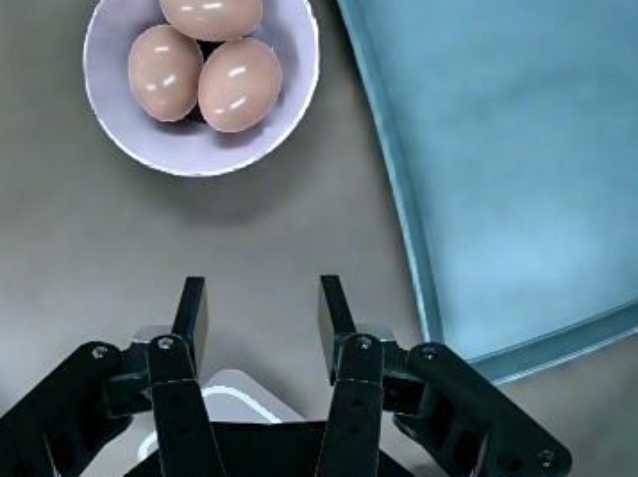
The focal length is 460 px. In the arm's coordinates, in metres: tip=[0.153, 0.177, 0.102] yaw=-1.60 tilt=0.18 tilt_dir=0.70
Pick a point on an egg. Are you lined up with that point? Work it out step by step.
Egg: pixel (159, 83)
Where the gripper would land: (280, 230)
Error right in the picture ≈ -0.057 m
Error up in the picture ≈ 0.084 m
Picture right, in the arm's axes = (cos(yaw), sin(yaw)) = (cos(-1.60), sin(-1.60)) = (-0.029, -1.000)
Picture up, in the arm's axes = (-sin(yaw), cos(yaw)) = (1.000, -0.029)
Move = error right * picture right + error up * picture up = -0.057 * (-0.029, -1.000) + 0.084 * (1.000, -0.029) = (0.086, 0.055) m
Target = tip + move = (0.153, 0.177) + (0.086, 0.055) = (0.239, 0.232) m
Distance to move = sqrt(0.086^2 + 0.055^2) = 0.102 m
Lined up (within 0.02 m)? 0.102 >= 0.02, so no
